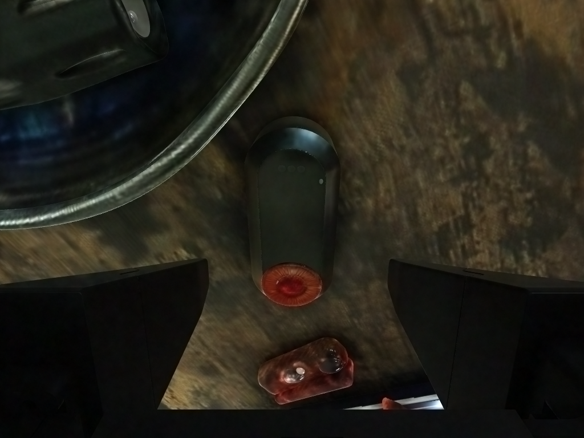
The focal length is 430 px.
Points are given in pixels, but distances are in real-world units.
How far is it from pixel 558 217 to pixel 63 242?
24.8 cm

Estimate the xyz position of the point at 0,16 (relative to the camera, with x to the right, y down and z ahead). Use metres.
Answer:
(-0.078, -0.054, 0.115)

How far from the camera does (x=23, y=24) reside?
11.6 cm

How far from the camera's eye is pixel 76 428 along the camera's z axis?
75mm

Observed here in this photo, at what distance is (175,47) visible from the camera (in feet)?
0.474

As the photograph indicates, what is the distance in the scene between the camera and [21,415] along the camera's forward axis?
74 mm

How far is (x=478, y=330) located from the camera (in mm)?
90

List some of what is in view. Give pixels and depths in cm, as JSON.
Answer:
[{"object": "dark grey cylinder", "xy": [301, 226], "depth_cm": 18.2}]

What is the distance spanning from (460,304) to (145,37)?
4.40 inches

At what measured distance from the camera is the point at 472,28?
0.512 feet

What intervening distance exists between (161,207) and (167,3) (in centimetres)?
9.8

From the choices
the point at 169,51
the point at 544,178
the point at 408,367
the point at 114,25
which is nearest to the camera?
the point at 114,25

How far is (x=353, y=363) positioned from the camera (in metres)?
0.276

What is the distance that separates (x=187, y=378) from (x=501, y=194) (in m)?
0.229

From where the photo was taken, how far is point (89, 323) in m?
0.077

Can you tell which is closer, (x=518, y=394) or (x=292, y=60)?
(x=518, y=394)

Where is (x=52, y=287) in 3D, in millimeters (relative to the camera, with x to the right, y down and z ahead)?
(-43, 12, 76)

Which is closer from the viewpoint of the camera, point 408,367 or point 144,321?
point 144,321
